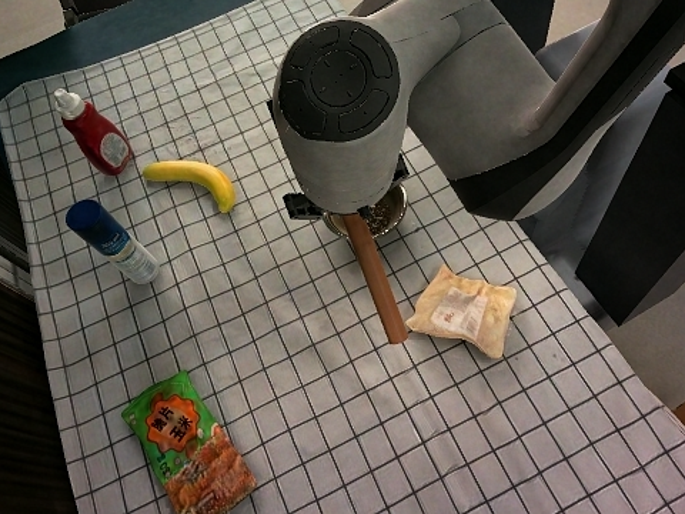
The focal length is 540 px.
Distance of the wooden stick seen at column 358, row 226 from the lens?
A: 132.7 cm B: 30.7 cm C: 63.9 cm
C: 63.9 cm

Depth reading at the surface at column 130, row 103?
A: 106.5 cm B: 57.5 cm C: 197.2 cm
A: 106.5 cm

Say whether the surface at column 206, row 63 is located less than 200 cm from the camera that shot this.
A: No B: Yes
B: Yes

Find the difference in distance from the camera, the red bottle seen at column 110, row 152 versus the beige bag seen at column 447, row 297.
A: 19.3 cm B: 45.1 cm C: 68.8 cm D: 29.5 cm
A: 19.3 cm

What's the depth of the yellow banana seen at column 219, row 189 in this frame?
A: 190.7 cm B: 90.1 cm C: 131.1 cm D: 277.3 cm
B: 90.1 cm

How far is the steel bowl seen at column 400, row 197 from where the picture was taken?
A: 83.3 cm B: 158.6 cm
A: 83.3 cm

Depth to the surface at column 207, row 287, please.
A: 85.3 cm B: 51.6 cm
A: 85.3 cm

